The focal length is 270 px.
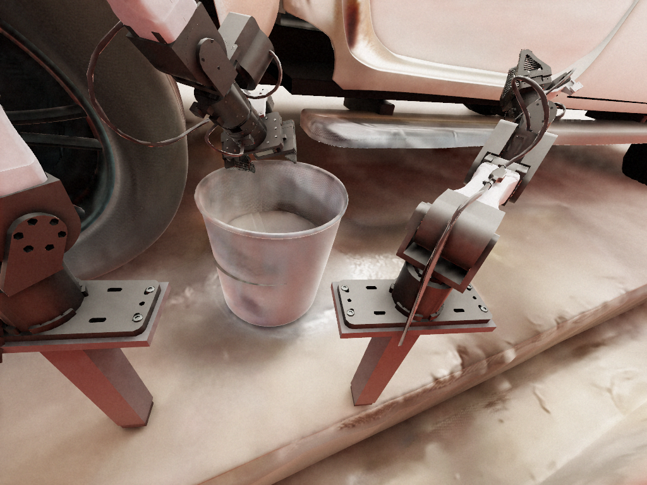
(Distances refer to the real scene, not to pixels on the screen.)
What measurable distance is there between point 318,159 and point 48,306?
1309 mm

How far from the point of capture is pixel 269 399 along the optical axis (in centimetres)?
54.5

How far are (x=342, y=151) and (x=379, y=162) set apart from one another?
22.6 centimetres

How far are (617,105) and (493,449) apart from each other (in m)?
1.339

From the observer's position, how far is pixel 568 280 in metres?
0.958

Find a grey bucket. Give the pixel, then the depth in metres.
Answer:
(299,216), 0.742 metres

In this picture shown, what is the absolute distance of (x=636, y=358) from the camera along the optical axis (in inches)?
45.01

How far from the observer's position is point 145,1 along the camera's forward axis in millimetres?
234

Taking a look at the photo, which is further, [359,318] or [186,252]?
[186,252]

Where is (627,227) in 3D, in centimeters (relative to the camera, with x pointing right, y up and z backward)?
(148.2, 7.5, -133.5)

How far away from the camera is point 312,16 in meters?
0.501

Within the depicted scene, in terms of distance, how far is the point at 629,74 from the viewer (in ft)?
3.041

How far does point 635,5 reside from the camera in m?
0.738

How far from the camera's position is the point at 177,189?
607 mm

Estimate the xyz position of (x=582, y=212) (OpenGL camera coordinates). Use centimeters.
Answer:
(131.6, 15.2, -139.1)

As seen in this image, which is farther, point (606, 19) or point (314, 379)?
point (606, 19)

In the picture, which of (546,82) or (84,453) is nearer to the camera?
(84,453)

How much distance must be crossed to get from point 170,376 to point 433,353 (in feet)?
1.931
